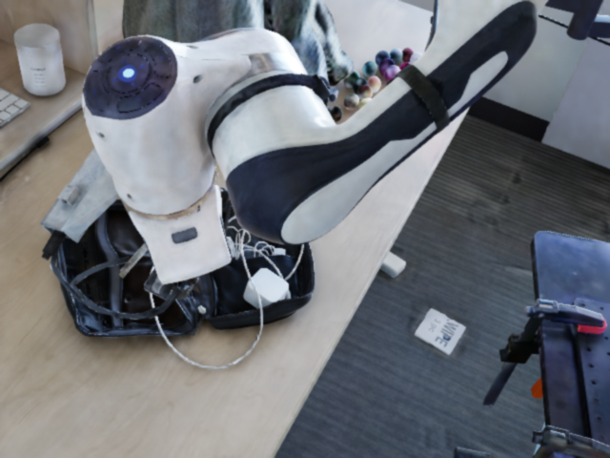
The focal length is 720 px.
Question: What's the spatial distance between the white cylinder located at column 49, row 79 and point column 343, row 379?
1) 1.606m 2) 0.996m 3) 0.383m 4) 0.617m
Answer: 2)

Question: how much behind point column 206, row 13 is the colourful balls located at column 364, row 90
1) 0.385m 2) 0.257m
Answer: 2)

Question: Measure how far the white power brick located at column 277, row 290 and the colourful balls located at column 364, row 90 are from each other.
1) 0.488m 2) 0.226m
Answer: 1)

